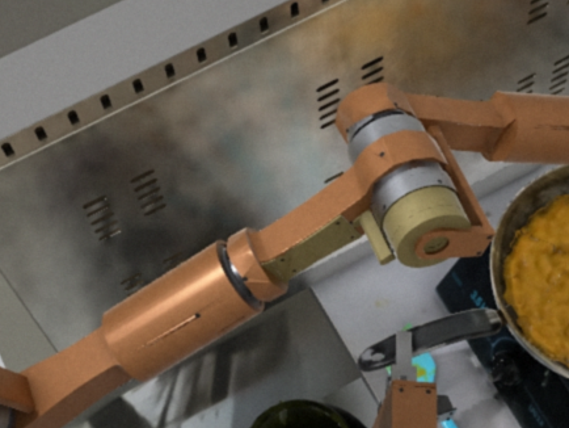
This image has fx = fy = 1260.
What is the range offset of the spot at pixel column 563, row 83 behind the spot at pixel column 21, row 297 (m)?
0.26 metres.
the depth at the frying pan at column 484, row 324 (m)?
1.35 metres.
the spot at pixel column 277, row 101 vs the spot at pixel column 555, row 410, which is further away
The spot at pixel column 555, row 410.
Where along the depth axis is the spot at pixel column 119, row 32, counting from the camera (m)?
1.05 metres.
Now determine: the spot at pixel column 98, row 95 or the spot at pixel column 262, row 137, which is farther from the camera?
The spot at pixel column 262, row 137.
